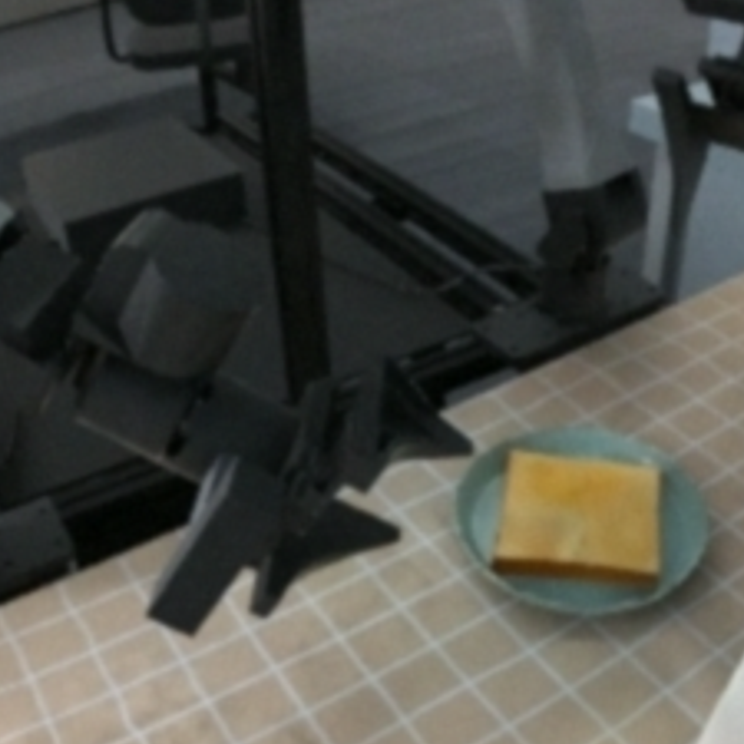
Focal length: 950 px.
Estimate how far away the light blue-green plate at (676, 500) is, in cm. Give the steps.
Actual size ≈ 18.4 cm
Opposite edges: (453, 519), (706, 519)
Apparent size = 706 − 453 = 253 px
Distance from the camera = focal length × actual size / apparent size = 950 × 18.4 / 253 = 69.1 cm
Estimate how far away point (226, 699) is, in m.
0.56
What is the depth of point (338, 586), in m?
0.64
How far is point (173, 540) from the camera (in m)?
0.68
